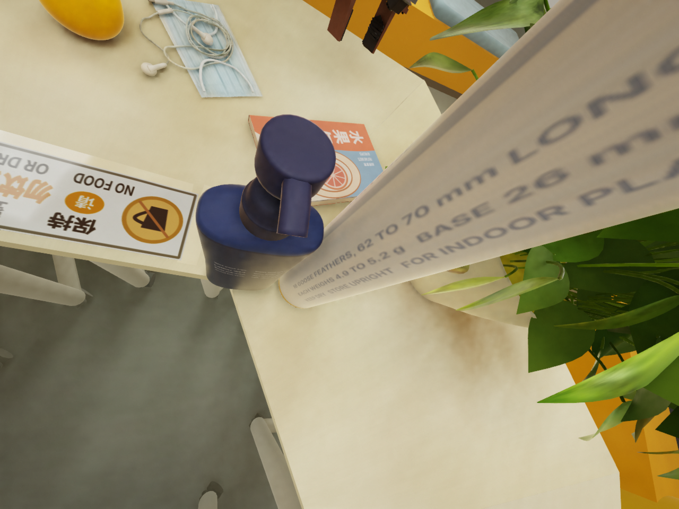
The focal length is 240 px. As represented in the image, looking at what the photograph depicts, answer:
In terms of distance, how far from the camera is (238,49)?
0.39 meters

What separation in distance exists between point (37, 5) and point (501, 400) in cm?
86.2

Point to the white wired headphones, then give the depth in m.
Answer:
(153, 68), 0.309 m

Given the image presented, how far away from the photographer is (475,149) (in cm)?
7.5

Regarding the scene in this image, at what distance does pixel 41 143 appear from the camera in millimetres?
248

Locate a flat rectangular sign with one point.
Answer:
(66, 211)

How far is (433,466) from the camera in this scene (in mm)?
338

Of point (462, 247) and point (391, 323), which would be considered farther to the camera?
point (391, 323)

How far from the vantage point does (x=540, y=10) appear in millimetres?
188

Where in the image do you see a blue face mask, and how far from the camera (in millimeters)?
[218,84], 355 millimeters

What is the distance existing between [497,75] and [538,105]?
0.02 meters

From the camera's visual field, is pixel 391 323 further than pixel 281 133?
Yes

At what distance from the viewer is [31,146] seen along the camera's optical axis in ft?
0.80

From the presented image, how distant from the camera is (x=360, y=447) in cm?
30.3

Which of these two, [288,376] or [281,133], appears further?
[288,376]

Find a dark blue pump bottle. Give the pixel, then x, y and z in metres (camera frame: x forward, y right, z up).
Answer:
(224,234), at (0.137, -0.065, 0.012)

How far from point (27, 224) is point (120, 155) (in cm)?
10.7

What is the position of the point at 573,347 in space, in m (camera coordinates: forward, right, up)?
(0.238, 0.232, -0.092)

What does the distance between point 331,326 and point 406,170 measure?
26.8 centimetres

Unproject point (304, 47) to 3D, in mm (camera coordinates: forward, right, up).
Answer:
(464, -68, 399)

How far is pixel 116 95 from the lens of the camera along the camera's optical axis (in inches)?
11.52
